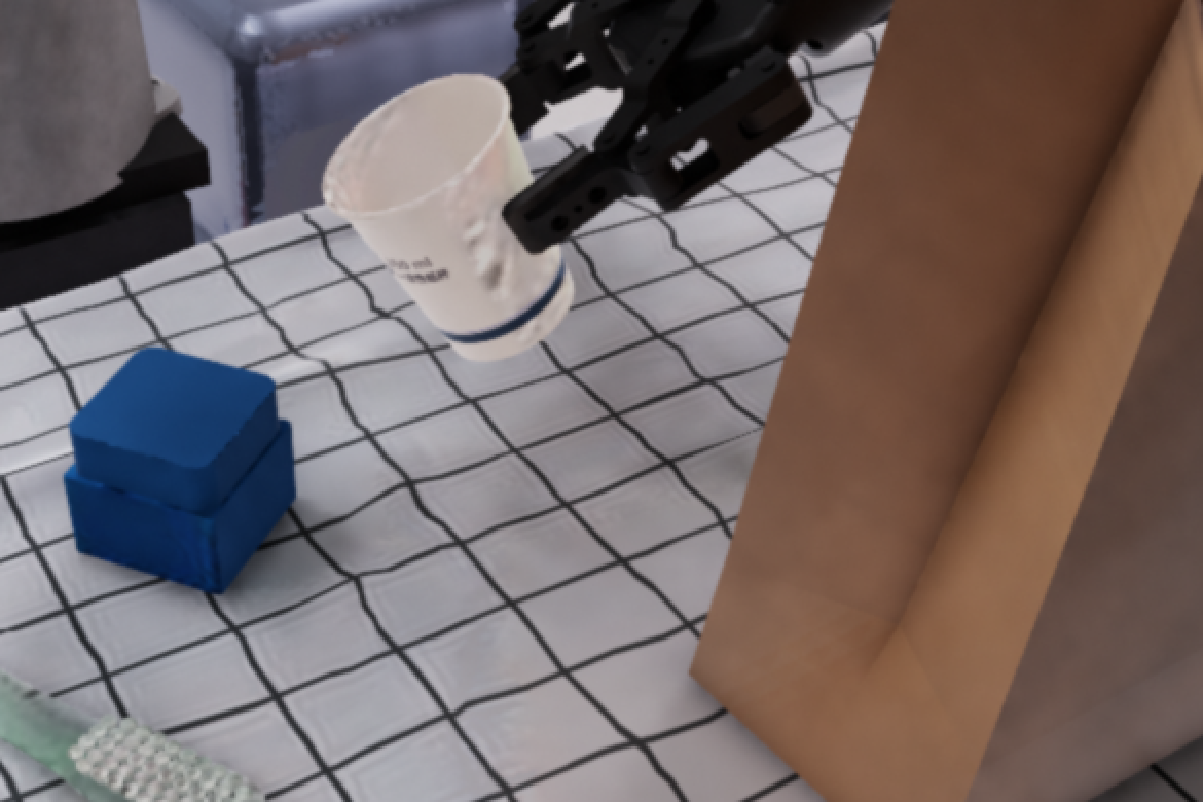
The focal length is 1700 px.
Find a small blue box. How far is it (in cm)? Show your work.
Position in the image: (161, 455)
Opposite edges: (147, 573), (212, 361)
Size in the image = sqrt((212 - 147)^2 + (573 - 361)^2) = 222 px
True size ≈ 8.3 cm
Distance = focal length * true size / size in the image = 1700 * 8.3 / 222 = 63.6 cm
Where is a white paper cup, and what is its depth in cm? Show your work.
Position in the image: (451, 169)
Opposite edges: (398, 96), (490, 361)
Size in the image = sqrt((490 - 398)^2 + (361 - 96)^2) = 281 px
True size ≈ 10.5 cm
Distance = focal length * true size / size in the image = 1700 * 10.5 / 281 = 63.5 cm
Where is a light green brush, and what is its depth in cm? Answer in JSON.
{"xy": [110, 763], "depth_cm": 55.2}
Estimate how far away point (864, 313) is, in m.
0.459
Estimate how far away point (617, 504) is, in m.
0.662
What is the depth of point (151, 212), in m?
0.834
